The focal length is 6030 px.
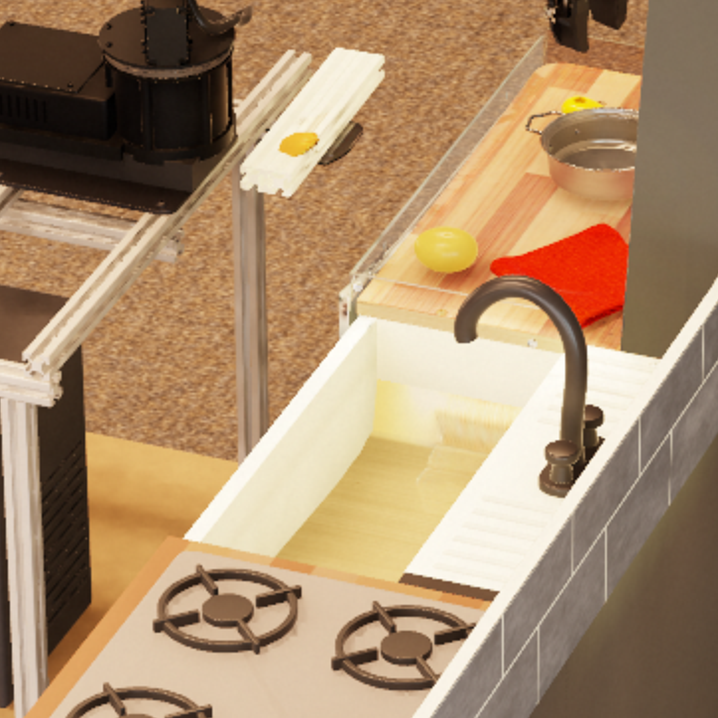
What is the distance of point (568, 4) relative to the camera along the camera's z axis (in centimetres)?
434.7

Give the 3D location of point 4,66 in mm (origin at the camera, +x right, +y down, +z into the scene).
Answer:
(-258, -214, 4413)

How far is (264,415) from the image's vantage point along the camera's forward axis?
15.418 feet

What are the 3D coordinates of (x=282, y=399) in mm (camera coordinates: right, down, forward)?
(-65, 35, 5152)

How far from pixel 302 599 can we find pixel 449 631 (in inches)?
4.26

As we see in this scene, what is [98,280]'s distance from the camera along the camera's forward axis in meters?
4.30

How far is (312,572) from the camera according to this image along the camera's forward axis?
3.94 m

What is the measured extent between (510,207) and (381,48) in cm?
135.8

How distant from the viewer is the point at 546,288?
3985mm

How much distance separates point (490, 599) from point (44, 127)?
66.6cm

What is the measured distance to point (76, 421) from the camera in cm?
446.2

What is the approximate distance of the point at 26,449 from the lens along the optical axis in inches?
167.29

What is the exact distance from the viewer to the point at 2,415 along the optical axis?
4.24 meters
